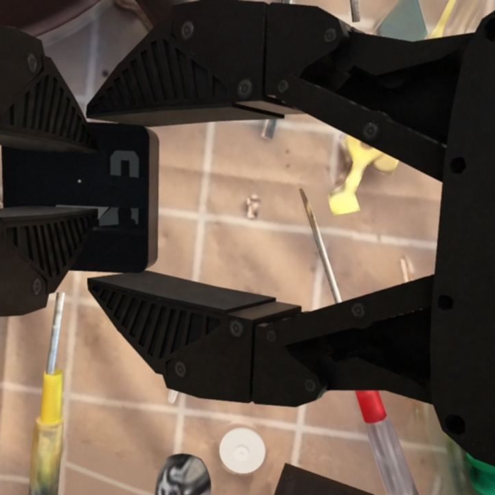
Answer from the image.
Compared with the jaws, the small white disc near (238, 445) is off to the right.
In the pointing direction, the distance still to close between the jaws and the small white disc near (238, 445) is 0.6 centimeters.
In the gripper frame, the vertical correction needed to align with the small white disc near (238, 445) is 10.9 centimeters down.
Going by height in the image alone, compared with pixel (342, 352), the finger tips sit higher.
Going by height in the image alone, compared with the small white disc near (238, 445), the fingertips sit higher.
